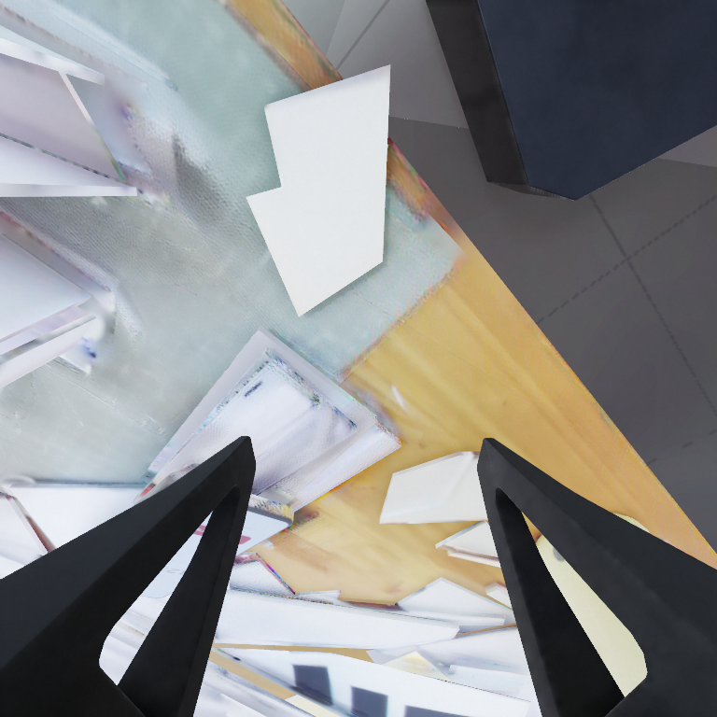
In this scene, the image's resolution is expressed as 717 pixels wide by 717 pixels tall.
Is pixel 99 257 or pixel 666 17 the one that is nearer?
pixel 99 257

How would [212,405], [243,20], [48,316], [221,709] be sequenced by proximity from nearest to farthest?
[243,20], [48,316], [212,405], [221,709]

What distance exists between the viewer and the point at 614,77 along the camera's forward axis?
1.531 ft

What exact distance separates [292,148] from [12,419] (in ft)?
0.689

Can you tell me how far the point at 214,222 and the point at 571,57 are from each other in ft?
1.990

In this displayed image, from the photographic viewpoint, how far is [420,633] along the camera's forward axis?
0.283 meters

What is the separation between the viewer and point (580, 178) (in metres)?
0.530

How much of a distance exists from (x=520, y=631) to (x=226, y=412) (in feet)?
0.416

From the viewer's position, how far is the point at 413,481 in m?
0.199

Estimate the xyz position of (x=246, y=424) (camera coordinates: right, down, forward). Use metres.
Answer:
(-0.051, 0.030, 0.150)

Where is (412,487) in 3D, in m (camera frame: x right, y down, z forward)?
(0.033, 0.080, 0.202)

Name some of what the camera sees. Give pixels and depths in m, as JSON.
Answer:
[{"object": "white foam slat", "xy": [237, 611], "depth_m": 0.269}, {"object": "white foam structure", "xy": [56, 120], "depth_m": 0.109}, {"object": "small white foam scrap", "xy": [313, 203], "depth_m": 0.118}]

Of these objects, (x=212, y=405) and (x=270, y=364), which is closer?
(x=270, y=364)

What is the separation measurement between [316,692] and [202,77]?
0.452m

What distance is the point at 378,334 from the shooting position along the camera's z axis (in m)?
0.152

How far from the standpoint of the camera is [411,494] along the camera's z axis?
205mm

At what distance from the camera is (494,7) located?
1.420 ft

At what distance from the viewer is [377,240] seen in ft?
0.408
